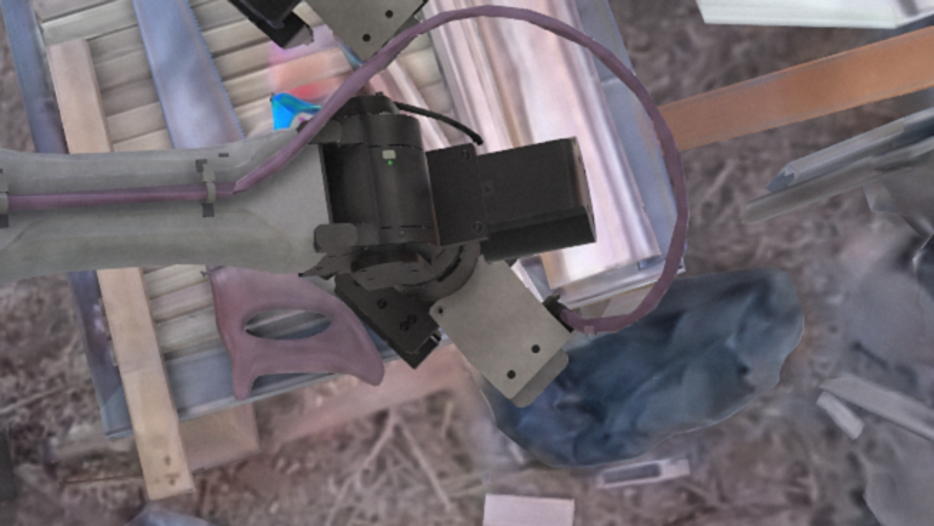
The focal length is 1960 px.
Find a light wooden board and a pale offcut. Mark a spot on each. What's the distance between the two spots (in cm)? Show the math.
Light wooden board: at (122, 300), depth: about 131.7 cm
Pale offcut: at (504, 505), depth: about 165.4 cm
Gap in the image plane: about 32.6 cm
Depth gap = 165.4 - 131.7 = 33.7 cm
Straight-line distance = sqrt(gap in the image plane^2 + depth gap^2) = sqrt(32.6^2 + 33.7^2) = 46.9 cm
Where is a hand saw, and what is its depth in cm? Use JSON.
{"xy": [252, 360], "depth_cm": 129.9}
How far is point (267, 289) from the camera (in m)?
1.31
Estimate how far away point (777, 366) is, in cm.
157.1
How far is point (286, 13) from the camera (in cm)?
120.2
